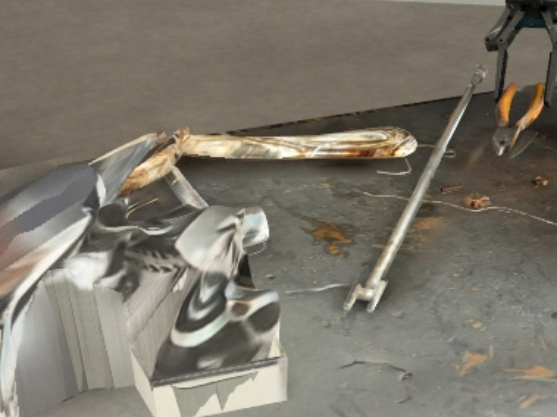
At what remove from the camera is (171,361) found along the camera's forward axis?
1052 millimetres

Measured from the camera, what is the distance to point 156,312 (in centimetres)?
108.8

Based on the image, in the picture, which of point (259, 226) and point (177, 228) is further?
point (259, 226)

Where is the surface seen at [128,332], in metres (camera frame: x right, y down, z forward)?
(-0.139, 0.115, 1.070)

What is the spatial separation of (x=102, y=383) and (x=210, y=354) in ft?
0.376

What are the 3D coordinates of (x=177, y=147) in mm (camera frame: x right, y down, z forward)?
(-138, -83, 1579)

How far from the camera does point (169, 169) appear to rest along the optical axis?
152.4cm

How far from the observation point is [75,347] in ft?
3.528

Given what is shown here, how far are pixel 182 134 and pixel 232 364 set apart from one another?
0.639m

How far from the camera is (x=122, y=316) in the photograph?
1061mm

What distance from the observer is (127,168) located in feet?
3.785

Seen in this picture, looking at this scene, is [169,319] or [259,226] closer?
[169,319]

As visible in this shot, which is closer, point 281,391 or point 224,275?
point 281,391

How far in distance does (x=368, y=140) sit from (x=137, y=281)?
0.576 meters

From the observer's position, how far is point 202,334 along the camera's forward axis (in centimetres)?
108.6

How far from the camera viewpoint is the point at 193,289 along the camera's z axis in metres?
1.099

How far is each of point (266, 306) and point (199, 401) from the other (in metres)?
0.114

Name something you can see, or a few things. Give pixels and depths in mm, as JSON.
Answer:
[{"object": "long metal rod", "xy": [396, 240], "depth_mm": 1319}, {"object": "orange handled pliers", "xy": [501, 132], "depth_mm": 1493}, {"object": "wire coil", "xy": [203, 146], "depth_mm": 1521}]
